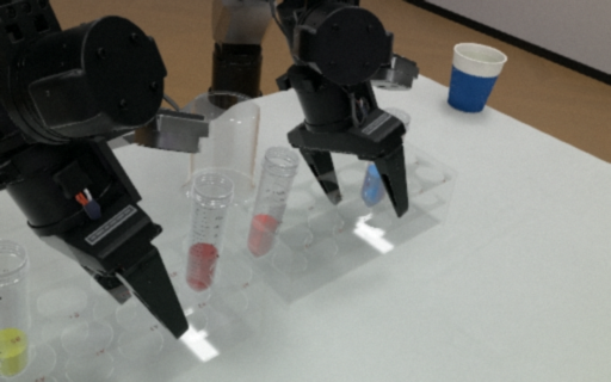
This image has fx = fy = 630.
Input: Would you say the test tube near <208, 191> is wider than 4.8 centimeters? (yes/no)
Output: No
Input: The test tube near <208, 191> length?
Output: About 6.5 centimeters
